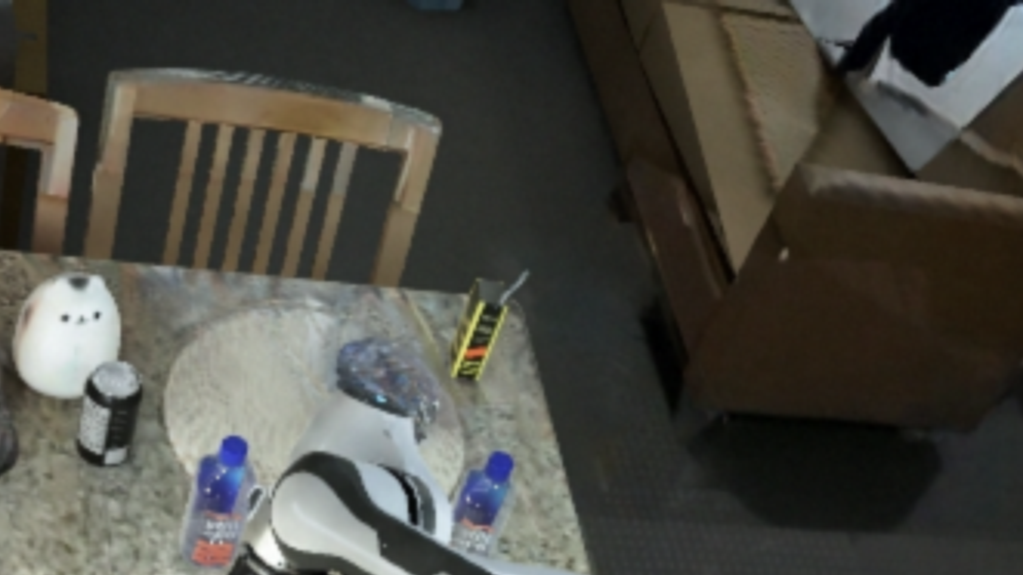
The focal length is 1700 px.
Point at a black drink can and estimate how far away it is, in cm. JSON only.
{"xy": [100, 412], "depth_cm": 189.2}
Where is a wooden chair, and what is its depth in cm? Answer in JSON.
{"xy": [282, 106], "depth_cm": 239.8}
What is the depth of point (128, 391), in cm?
189.4
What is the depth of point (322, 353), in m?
2.184
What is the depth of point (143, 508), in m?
1.940
